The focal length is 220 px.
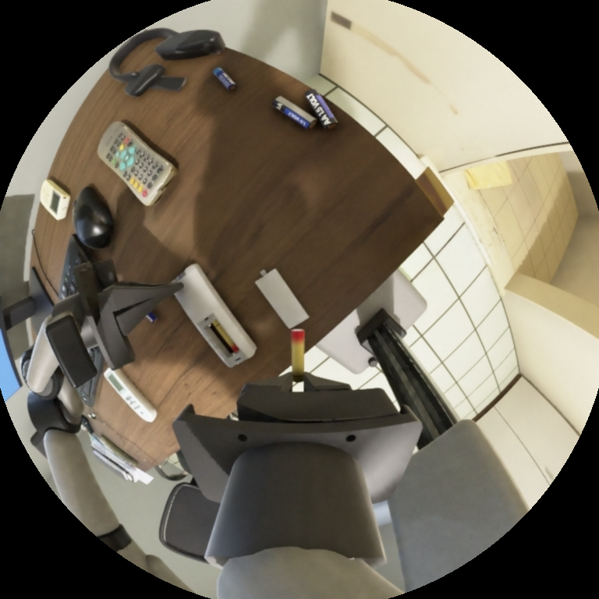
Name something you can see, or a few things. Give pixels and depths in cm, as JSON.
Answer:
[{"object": "gold battery", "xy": [295, 368], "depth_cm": 16.6}, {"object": "white flat rectangular block", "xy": [274, 289], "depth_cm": 22.4}, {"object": "grey remote", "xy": [150, 168], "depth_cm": 16.0}, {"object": "dark battery", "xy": [312, 97], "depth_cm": 14.7}, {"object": "black headset", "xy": [179, 86], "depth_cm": 13.8}, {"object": "white remote control", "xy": [199, 288], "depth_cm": 21.0}]

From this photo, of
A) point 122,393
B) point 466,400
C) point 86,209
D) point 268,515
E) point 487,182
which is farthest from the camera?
point 466,400

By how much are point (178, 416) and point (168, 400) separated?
0.313m

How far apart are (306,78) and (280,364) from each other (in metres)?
1.166

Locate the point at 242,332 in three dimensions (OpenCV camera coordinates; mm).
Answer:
(-64, 37, 233)

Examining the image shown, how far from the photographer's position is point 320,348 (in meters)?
0.880

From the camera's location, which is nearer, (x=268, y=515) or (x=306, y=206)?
(x=268, y=515)

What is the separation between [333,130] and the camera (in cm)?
17.0

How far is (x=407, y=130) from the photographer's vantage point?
657 millimetres

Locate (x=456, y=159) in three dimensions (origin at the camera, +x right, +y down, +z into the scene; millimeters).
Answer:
(629, -560, 567)

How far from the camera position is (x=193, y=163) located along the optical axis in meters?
0.182

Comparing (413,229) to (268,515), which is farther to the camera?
(413,229)

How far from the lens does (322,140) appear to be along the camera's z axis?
175 mm

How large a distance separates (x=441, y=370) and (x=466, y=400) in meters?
0.595

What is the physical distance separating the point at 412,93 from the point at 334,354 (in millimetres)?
1095

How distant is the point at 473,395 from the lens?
1.252 metres

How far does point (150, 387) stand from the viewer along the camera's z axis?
0.943 ft

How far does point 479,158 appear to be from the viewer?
0.458 meters
